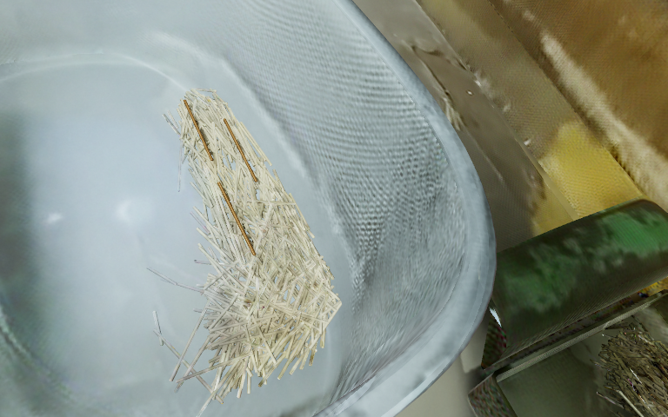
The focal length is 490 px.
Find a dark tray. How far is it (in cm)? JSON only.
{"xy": [529, 307], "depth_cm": 12.3}
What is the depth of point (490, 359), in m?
0.125
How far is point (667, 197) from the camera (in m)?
0.169
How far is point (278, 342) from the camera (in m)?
0.117
